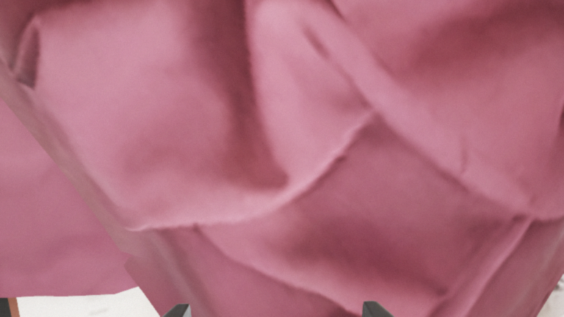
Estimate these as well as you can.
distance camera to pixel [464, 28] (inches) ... 6
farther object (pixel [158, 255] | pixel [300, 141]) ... pixel [158, 255]
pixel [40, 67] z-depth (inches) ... 6
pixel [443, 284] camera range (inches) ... 6
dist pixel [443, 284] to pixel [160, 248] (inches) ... 3
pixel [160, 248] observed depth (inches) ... 6
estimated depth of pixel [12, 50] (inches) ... 6
